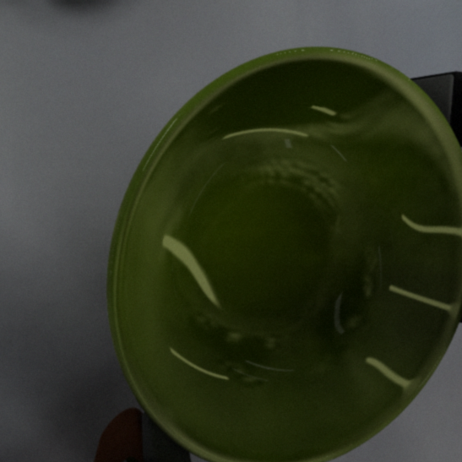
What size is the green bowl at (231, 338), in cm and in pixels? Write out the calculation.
True size ≈ 14.8 cm
Edges: (193, 455), (388, 65)
Size in pixels = √((388 - 193)² + (455 - 65)²) = 436 px
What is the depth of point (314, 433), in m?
0.15
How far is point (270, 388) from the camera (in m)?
0.17
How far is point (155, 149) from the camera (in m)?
0.10
